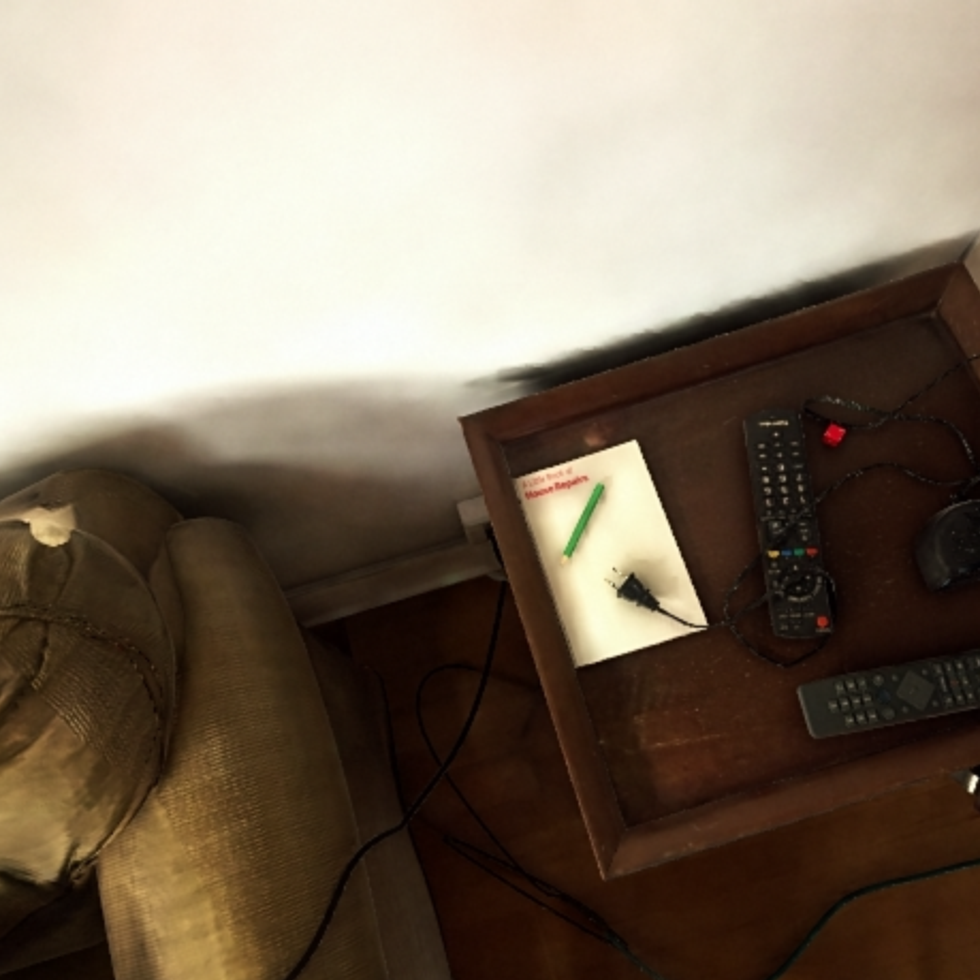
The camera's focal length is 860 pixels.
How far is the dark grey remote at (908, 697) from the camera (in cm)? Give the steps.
True size: about 4.6 cm
Edge pixels: (901, 664), (913, 721)
Size in pixels = sqrt((913 - 901)^2 + (721 - 664)^2) = 58 px
Distance from the camera = focal length * true size / size in pixels = 860 * 4.6 / 58 = 68.2 cm
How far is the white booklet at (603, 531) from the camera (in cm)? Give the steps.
True size: about 18.6 cm
Edge pixels: (579, 459), (642, 648)
Size in pixels = sqrt((642 - 579)^2 + (648 - 459)^2) = 199 px
Distance from the camera = focal length * true size / size in pixels = 860 * 18.6 / 199 = 80.4 cm
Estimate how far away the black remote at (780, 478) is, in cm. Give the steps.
True size: about 11.1 cm
Edge pixels: (771, 407), (787, 524)
Size in pixels = sqrt((787 - 771)^2 + (524 - 407)^2) = 118 px
Distance from the camera = focal length * true size / size in pixels = 860 * 11.1 / 118 = 80.9 cm
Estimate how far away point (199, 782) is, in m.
0.716
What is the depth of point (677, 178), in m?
0.649
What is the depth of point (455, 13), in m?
0.465
